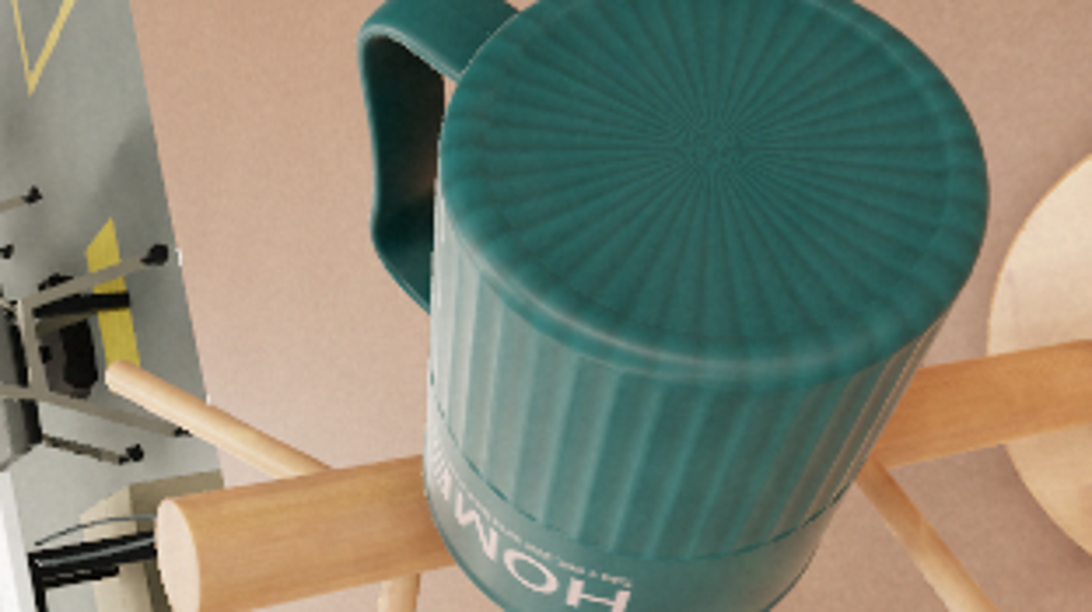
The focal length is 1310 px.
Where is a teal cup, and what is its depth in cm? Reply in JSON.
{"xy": [680, 239], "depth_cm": 17.5}
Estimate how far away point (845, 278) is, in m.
0.171
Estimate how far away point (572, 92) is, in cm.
18.8
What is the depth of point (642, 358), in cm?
16.6
